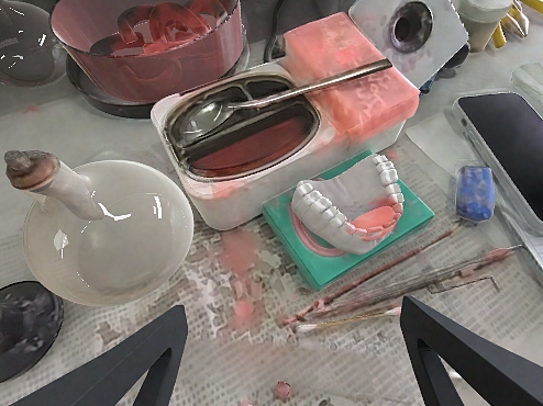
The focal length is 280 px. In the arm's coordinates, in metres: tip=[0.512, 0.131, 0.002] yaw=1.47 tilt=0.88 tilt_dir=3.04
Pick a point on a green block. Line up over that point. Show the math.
Green block: at (318, 254)
Going straight down, the gripper lands at: (292, 328)
Error right in the image ≈ 0.018 m
Error up in the image ≈ 0.044 m
Image right, in the arm's axes = (cos(yaw), sin(yaw)) = (cos(1.47), sin(1.47)) = (0.101, 0.995)
Image up, in the arm's axes = (-sin(yaw), cos(yaw)) = (-0.995, 0.101)
Move = error right × image right + error up × image up = 0.018 × (0.101, 0.995) + 0.044 × (-0.995, 0.101) = (-0.042, 0.022) m
New position = tip + move = (0.512, 0.131) + (-0.042, 0.022) = (0.470, 0.153) m
Distance to move = √((-0.042)² + 0.022²) = 0.047 m
Lined up before moving (within 0.02 m)? 0.047 ≥ 0.02, so no
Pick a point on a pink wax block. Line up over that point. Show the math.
Pink wax block: at (369, 108)
Going straight down, the gripper lands at: (292, 328)
Error right in the image ≈ 0.060 m
Error up in the image ≈ 0.144 m
Image right, in the arm's axes = (cos(yaw), sin(yaw)) = (cos(1.47), sin(1.47)) = (0.101, 0.995)
Image up, in the arm's axes = (-sin(yaw), cos(yaw)) = (-0.995, 0.101)
Move = error right × image right + error up × image up = 0.060 × (0.101, 0.995) + 0.144 × (-0.995, 0.101) = (-0.137, 0.074) m
New position = tip + move = (0.512, 0.131) + (-0.137, 0.074) = (0.375, 0.205) m
Distance to move = √((-0.137)² + 0.074²) = 0.156 m
Lined up before moving (within 0.02 m)? 0.156 ≥ 0.02, so no
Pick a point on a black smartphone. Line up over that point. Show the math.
Black smartphone: at (512, 142)
Going straight down, the gripper lands at: (292, 328)
Error right in the image ≈ 0.198 m
Error up in the image ≈ 0.147 m
Image right, in the arm's axes = (cos(yaw), sin(yaw)) = (cos(1.47), sin(1.47)) = (0.101, 0.995)
Image up, in the arm's axes = (-sin(yaw), cos(yaw)) = (-0.995, 0.101)
Move = error right × image right + error up × image up = 0.198 × (0.101, 0.995) + 0.147 × (-0.995, 0.101) = (-0.126, 0.212) m
New position = tip + move = (0.512, 0.131) + (-0.126, 0.212) = (0.386, 0.343) m
Distance to move = √((-0.126)² + 0.212²) = 0.247 m
Lined up before moving (within 0.02 m)? 0.247 ≥ 0.02, so no
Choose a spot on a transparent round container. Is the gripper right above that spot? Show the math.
Transparent round container: at (19, 44)
Going straight down, the gripper lands at: (292, 328)
Error right in the image ≈ -0.262 m
Error up in the image ≈ 0.248 m
Image right, in the arm's axes = (cos(yaw), sin(yaw)) = (cos(1.47), sin(1.47)) = (0.101, 0.995)
Image up, in the arm's axes = (-sin(yaw), cos(yaw)) = (-0.995, 0.101)
Move = error right × image right + error up × image up = -0.262 × (0.101, 0.995) + 0.248 × (-0.995, 0.101) = (-0.273, -0.236) m
New position = tip + move = (0.512, 0.131) + (-0.273, -0.236) = (0.239, -0.105) m
Distance to move = √((-0.273)² + (-0.236)²) = 0.361 m
Lined up (within 0.02 m)? 0.361 ≥ 0.02, so no
